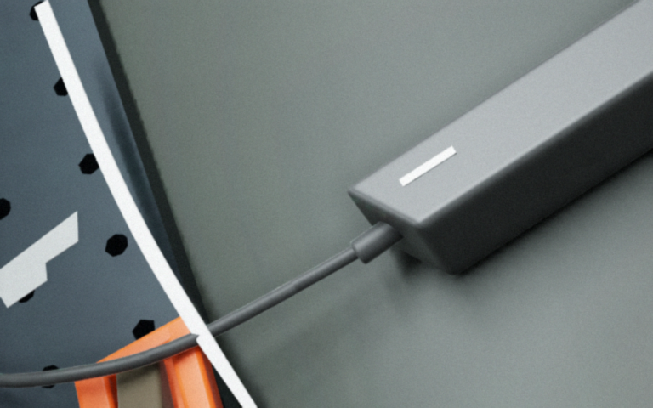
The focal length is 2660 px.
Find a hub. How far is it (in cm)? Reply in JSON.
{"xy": [519, 180], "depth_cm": 59.6}
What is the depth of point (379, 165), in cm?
63.6
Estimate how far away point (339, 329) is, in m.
0.62
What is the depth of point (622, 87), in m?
0.59
